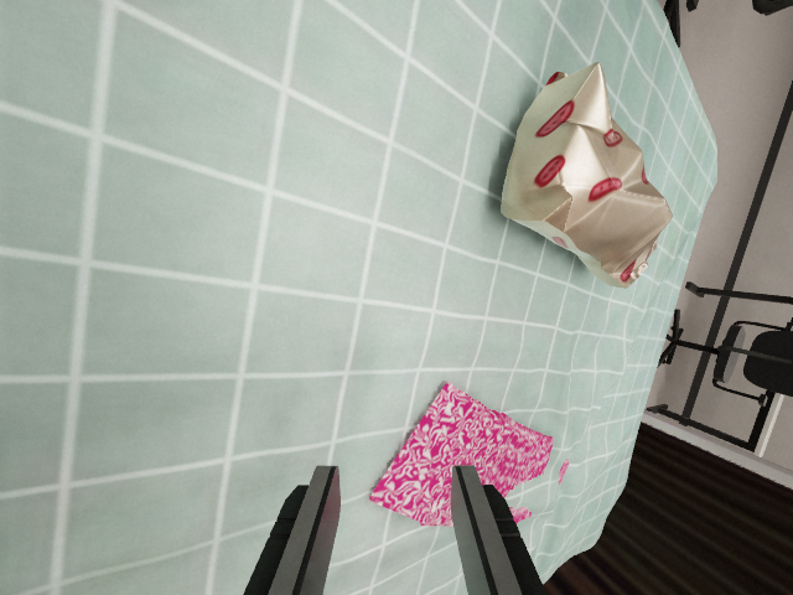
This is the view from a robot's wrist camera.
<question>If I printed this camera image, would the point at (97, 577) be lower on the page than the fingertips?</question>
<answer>Yep.</answer>
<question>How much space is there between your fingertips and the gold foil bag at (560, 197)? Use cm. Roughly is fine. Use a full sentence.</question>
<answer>Distance from the claw tips to the gold foil bag is estimated at 15 cm.</answer>
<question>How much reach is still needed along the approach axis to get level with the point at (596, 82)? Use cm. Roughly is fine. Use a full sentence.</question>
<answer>Moving straight along its axis, the tool tip reaches the level of the point at (596, 82) after 8 cm.</answer>
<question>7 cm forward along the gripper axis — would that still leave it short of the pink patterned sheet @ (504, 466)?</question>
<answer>yep</answer>
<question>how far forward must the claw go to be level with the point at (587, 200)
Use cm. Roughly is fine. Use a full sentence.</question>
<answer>The forward distance from the fingertips along the tool axis to the point at (587, 200) is 8 cm.</answer>
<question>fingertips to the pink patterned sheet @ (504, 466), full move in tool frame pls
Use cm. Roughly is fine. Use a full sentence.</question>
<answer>Shift 9 cm to the right, 10 cm down and 12 cm forward.</answer>
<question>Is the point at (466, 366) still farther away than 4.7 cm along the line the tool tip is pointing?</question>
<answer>yep</answer>
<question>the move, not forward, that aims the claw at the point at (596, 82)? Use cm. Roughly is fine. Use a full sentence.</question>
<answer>Relative to where the gripper currently aims, the point at (596, 82) lies 10 cm to the right and 16 cm up.</answer>
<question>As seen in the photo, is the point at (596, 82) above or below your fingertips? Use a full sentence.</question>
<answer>The point at (596, 82) appears above the fingertips in the photo.</answer>
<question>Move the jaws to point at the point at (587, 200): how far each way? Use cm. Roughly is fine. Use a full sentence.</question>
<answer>The gripper is lined up with the point at (587, 200) once it moves 10 cm to the right and 10 cm up.</answer>
